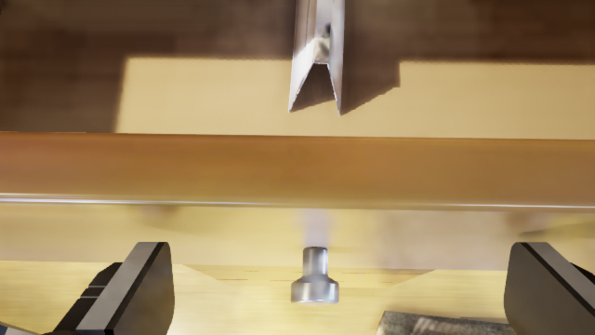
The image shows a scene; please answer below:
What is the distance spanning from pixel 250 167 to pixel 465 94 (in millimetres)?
157

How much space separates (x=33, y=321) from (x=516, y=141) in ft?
4.25

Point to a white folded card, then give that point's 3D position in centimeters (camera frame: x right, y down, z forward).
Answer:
[317,16], at (0.8, -6.0, 18.8)

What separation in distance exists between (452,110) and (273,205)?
0.15m

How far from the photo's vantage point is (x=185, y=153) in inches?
3.81

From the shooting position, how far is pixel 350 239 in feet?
0.43

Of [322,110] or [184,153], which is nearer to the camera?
[184,153]

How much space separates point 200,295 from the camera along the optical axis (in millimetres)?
1148

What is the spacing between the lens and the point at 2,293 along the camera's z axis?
1.16 metres

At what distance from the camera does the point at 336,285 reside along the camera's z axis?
5.60 inches

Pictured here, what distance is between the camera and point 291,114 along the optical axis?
21.8cm

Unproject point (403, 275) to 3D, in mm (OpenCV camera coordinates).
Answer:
(169, 172, 756)

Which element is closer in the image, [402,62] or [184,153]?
[184,153]

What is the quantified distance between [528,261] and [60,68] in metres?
0.21

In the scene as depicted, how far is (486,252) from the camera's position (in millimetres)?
151

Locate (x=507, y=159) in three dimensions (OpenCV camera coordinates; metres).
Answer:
(0.042, -0.002, 0.095)

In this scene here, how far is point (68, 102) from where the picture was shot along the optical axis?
0.22m

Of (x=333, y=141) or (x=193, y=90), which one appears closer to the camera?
(x=333, y=141)
